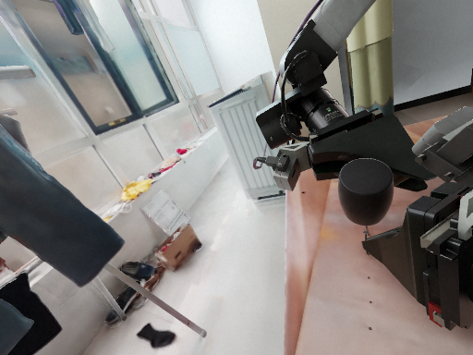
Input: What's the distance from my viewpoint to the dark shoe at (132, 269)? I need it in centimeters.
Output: About 135 centimeters.
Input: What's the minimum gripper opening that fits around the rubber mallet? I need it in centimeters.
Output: Something like 6 centimeters.
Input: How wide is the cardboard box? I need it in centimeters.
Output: The cardboard box: about 21 centimeters.
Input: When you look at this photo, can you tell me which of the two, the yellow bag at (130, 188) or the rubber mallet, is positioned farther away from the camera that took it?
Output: Probably the yellow bag.
